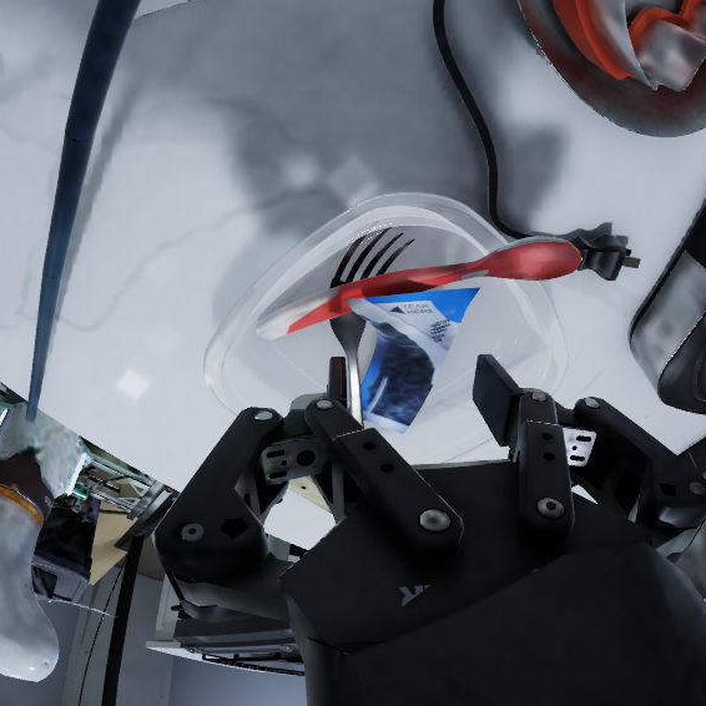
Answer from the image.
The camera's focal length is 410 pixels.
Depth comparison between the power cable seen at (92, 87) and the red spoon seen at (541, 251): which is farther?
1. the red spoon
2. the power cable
1.
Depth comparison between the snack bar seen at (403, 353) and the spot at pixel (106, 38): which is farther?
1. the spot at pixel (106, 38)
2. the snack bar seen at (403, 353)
2.
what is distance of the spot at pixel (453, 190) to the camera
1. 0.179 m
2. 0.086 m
1.
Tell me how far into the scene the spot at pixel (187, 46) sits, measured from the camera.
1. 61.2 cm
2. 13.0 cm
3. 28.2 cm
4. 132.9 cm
2.
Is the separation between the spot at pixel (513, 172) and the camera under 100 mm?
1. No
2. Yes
1.
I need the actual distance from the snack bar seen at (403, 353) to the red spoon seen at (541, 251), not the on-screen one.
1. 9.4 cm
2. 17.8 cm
1.
